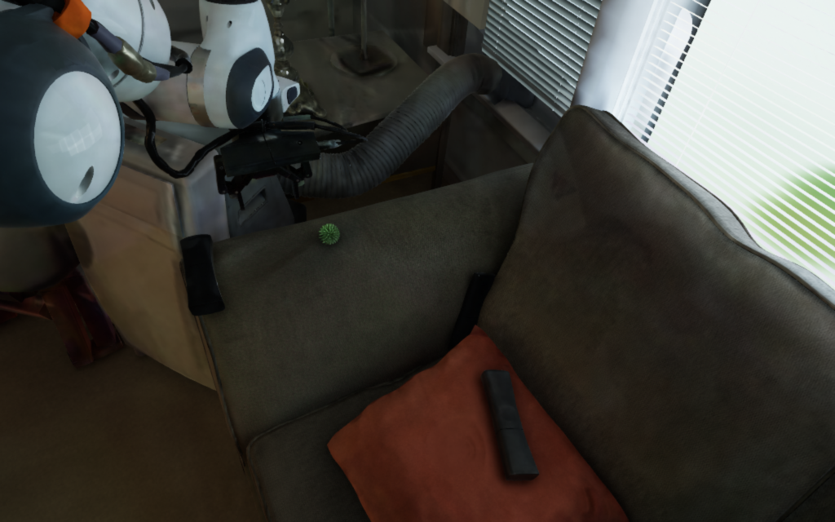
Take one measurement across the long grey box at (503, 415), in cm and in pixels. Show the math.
Actual span ≈ 19.1 cm
Edges: (490, 369), (523, 480)
Span in the image = √((523 − 490)² + (480 − 369)²) = 116 px
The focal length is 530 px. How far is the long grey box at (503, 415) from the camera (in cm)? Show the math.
Distance = focal length × actual span / span in the image = 530 × 19.1 / 116 = 87.3 cm
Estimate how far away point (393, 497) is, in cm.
83.6
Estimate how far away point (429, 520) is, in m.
0.80
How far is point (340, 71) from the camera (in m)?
1.81
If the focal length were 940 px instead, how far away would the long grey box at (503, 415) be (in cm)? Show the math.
Distance = focal length × actual span / span in the image = 940 × 19.1 / 116 = 154.8 cm
